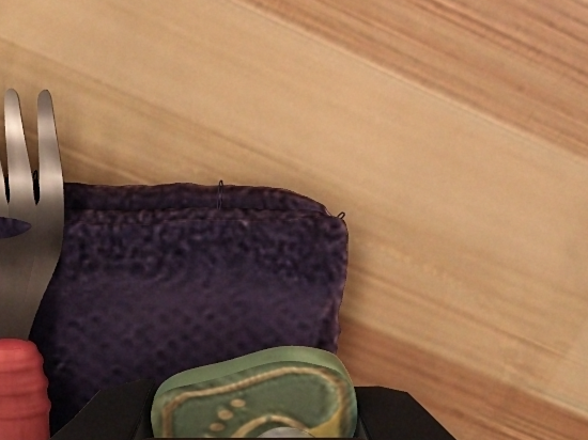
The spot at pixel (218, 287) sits 154 mm from the camera.
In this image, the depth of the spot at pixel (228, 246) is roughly 151 mm.
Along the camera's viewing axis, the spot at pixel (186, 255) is 151 mm out.
